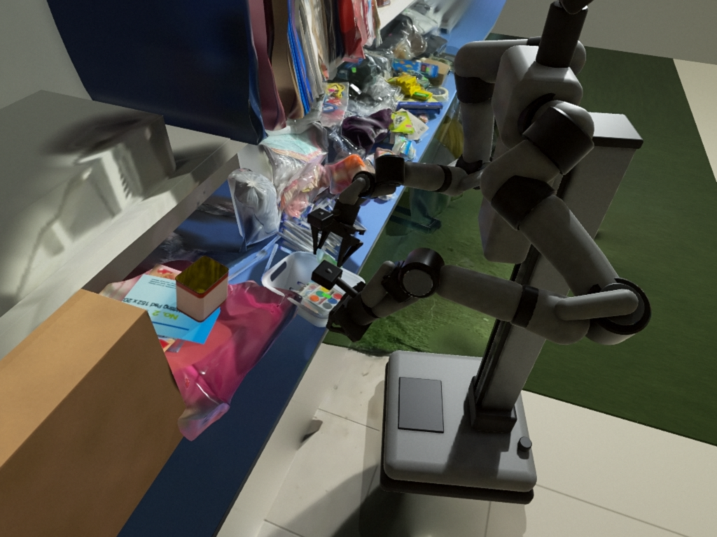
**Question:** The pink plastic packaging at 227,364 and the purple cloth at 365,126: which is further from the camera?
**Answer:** The purple cloth

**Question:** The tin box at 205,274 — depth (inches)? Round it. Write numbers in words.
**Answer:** Forty-four inches

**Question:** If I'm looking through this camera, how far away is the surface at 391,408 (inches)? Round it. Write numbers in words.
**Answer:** Sixty-four inches

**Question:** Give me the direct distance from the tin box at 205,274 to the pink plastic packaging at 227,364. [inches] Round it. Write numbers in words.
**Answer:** Nine inches

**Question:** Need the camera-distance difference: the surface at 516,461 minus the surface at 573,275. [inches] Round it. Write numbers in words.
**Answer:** Thirty inches

